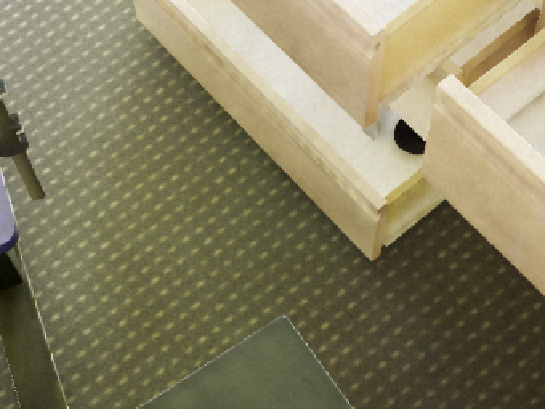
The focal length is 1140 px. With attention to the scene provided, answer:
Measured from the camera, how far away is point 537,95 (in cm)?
133.2

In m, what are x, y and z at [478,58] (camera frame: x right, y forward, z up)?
(0.262, 1.492, 0.187)

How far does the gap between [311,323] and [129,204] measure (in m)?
0.364

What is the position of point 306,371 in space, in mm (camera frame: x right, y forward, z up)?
(37, 1310, -187)

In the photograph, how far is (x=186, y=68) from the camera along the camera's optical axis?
6.447 ft

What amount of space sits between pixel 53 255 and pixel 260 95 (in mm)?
449

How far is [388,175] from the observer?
1.852 metres

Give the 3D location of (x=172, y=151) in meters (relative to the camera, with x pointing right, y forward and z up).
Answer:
(-0.171, 1.951, 0.090)

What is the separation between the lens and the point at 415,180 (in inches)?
66.79

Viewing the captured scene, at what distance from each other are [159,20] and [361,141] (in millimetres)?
394

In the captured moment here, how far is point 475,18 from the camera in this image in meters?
1.356

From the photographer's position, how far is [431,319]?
1818 millimetres

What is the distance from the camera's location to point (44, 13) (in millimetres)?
2077

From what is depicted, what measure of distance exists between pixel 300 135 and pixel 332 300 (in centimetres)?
29.1

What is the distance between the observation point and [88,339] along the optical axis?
5.958 ft

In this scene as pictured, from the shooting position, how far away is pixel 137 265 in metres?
1.866
